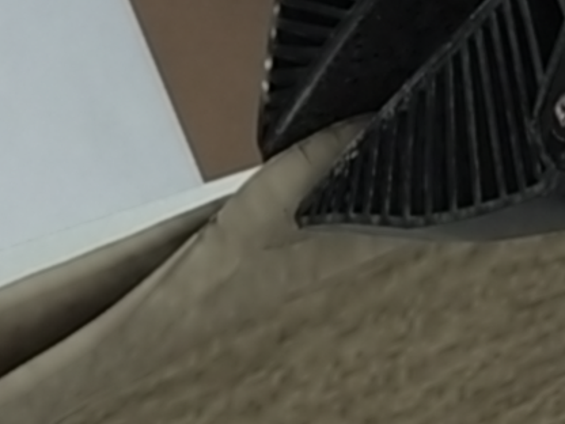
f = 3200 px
Taking depth into account, the spot at <11, 241> and the spot at <425, 71> are 55 in apart.
The real-world distance between the spot at <535, 256> and the spot at <537, 154> is approximately 3 in.
The real-world distance between the spot at <361, 195> and the spot at <200, 89> is approximately 55 in.
